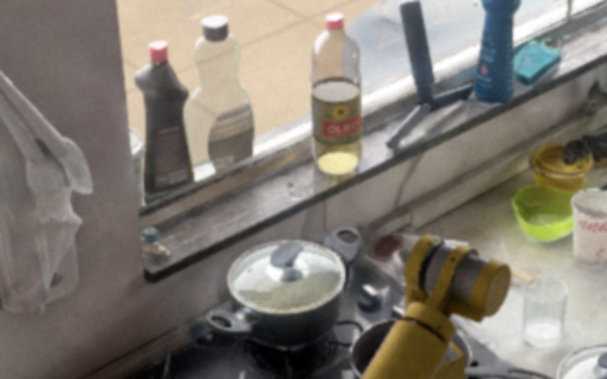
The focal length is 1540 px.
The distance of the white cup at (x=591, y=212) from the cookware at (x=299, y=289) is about 58 centimeters.
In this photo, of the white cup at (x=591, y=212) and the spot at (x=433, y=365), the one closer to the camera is the spot at (x=433, y=365).
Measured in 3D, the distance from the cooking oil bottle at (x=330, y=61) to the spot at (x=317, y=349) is 43 centimeters.
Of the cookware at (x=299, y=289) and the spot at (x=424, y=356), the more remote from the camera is the cookware at (x=299, y=289).
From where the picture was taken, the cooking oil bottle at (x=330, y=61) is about 233 centimeters away.
